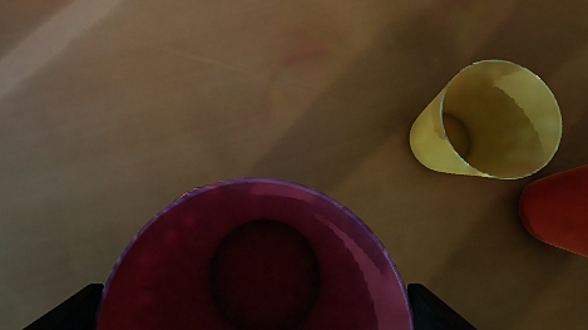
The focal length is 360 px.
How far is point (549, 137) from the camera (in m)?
0.228
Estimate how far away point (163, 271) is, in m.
0.115
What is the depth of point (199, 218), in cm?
11.4
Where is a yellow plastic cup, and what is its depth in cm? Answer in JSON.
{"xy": [495, 116], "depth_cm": 27.2}
